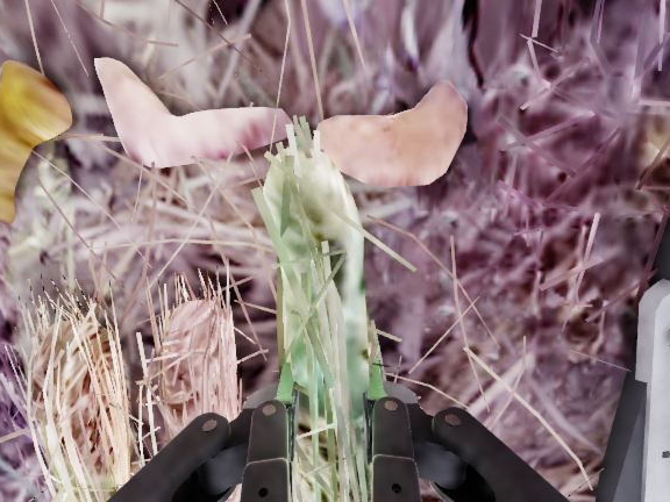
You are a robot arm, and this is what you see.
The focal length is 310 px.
Operator: Estimate the distance between the camera and the yellow leaf at pixel x=18, y=95.
Robot: 129 millimetres
Operator: Estimate the true distance between the yellow leaf at pixel x=18, y=95 and the pale pink leaf at pixel x=139, y=107.
Robot: 50 millimetres
Operator: How far off is the pale pink leaf at pixel x=139, y=107 from whoever took this picture?
Robot: 133 millimetres
